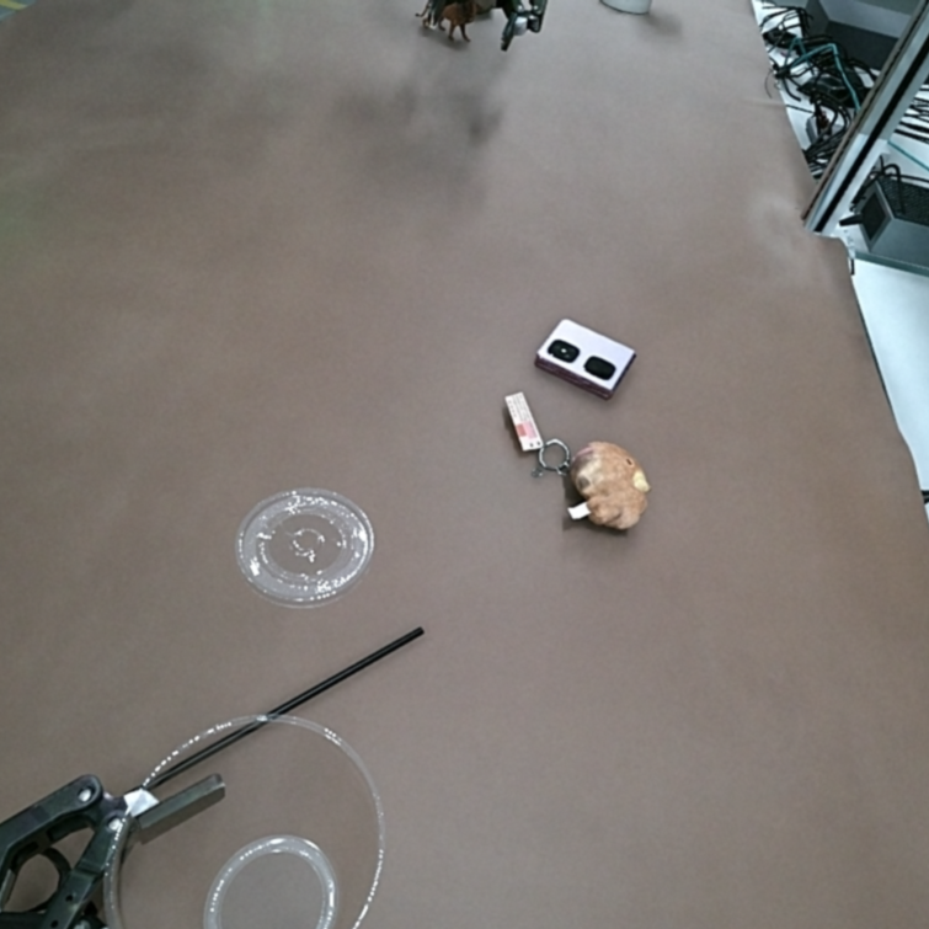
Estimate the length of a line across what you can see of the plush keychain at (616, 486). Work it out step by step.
True span ≈ 6.3 cm
Edges: (571, 476), (644, 493)
Span in the image = √((644 − 571)² + (493 − 476)²) = 75 px
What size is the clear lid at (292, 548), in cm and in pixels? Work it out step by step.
True span ≈ 10.0 cm
Edges: (235, 548), (374, 548)
Span in the image = 374 − 235 = 139 px
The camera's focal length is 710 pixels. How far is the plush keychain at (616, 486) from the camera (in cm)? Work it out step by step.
Depth = focal length × true span ÷ span in the image = 710 × 6.3 ÷ 75 = 59.6 cm
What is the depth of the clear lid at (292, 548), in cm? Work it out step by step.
Depth = focal length × true span ÷ span in the image = 710 × 10.0 ÷ 139 = 51.1 cm
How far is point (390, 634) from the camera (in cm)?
50.8
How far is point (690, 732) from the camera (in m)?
0.502
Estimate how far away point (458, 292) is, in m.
0.779
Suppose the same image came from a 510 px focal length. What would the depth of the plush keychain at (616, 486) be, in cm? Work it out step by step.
Depth = focal length × true span ÷ span in the image = 510 × 6.3 ÷ 75 = 42.8 cm
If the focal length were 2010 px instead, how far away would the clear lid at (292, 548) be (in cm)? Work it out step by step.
Depth = focal length × true span ÷ span in the image = 2010 × 10.0 ÷ 139 = 144.6 cm
